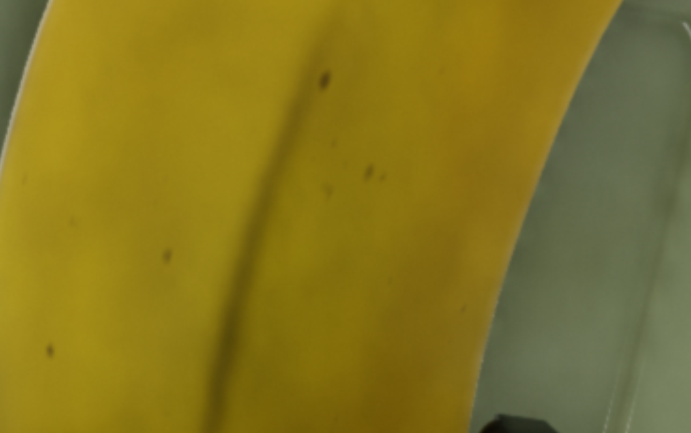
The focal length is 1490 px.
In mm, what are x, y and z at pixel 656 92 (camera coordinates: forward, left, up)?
(154, -31, 13)

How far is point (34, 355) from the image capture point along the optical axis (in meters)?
0.095

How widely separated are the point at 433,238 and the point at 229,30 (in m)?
0.018

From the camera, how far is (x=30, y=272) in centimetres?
9.5

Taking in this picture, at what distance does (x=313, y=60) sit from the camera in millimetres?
86

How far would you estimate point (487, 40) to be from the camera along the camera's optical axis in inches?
3.59

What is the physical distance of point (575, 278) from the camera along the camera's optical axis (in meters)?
0.158

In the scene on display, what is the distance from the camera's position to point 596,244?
0.516 ft

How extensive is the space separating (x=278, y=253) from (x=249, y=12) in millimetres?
14

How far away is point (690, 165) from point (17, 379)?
0.083 m

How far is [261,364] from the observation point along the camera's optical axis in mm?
89

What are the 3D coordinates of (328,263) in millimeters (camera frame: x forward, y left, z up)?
(89, 1, -3)

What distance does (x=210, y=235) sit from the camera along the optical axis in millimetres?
88

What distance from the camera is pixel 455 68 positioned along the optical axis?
9.0cm

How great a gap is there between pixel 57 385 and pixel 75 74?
0.020 meters

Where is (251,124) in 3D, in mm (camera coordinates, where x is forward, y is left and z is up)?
(87, 5, 5)
